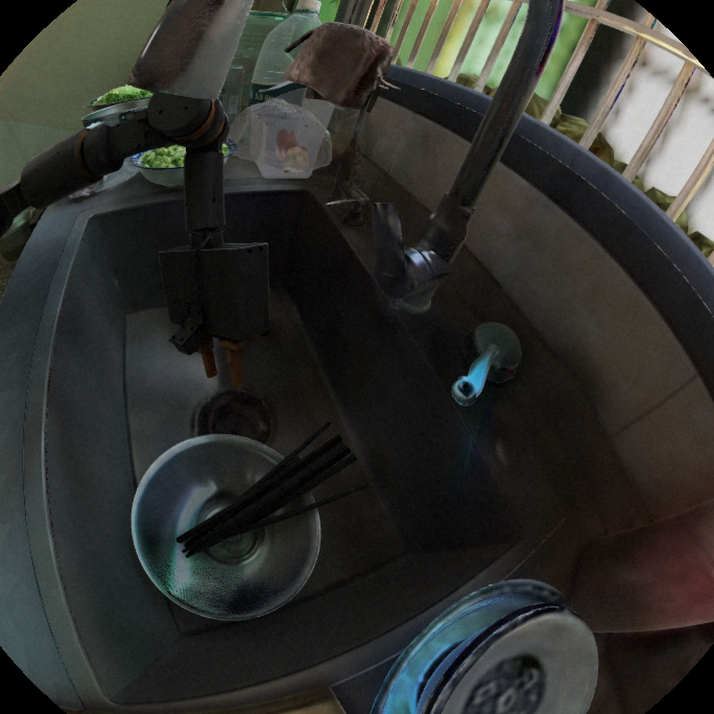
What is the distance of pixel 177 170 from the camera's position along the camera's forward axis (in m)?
0.340

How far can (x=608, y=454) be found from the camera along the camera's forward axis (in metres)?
0.245

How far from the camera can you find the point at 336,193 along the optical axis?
1.454ft

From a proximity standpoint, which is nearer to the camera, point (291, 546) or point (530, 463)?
point (530, 463)

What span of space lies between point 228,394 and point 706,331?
1.944 feet

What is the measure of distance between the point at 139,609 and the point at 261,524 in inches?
6.85

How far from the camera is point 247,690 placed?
107mm

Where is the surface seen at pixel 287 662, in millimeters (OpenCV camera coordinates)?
(-48, 213, 141)

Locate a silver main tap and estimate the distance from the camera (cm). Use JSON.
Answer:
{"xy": [526, 71], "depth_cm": 14.1}

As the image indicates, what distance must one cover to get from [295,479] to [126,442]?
0.872ft

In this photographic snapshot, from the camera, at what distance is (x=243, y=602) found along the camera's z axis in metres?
0.241

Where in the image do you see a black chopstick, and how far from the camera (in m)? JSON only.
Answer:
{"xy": [274, 520], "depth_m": 0.297}

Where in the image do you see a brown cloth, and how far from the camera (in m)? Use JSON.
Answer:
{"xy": [359, 67], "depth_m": 0.261}

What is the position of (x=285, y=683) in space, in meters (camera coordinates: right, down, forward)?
(-0.045, 0.206, 0.118)

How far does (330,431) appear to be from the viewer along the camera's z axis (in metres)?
0.460

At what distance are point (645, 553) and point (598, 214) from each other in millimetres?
311

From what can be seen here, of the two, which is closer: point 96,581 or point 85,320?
point 96,581

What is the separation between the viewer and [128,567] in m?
0.215

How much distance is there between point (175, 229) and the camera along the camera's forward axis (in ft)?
1.354

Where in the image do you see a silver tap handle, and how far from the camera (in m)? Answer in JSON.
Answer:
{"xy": [405, 277], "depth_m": 0.263}

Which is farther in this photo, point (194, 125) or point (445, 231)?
point (445, 231)
